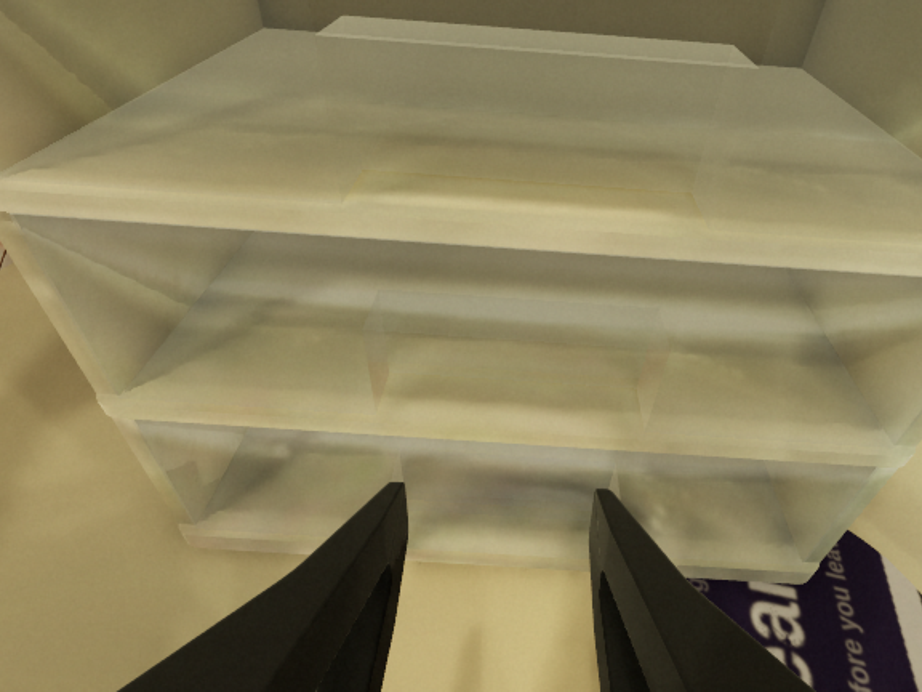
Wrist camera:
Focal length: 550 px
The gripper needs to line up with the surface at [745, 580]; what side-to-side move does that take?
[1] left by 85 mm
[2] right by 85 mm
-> [2] right by 85 mm
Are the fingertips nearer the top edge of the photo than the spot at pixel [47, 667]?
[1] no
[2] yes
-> [2] yes
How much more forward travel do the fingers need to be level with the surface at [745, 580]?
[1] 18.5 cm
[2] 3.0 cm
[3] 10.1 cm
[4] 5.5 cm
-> [4] 5.5 cm
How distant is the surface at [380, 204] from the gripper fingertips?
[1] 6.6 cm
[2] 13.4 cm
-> [1] 6.6 cm
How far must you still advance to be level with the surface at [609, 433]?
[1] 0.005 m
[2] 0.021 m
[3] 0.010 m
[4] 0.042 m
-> [4] 0.042 m
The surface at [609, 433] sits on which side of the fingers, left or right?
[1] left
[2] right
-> [2] right
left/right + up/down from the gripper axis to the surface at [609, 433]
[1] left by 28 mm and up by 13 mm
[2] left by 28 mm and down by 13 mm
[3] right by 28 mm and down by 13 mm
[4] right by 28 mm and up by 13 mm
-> [3] right by 28 mm and down by 13 mm
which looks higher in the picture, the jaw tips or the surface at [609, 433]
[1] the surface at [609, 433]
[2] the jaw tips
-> [1] the surface at [609, 433]
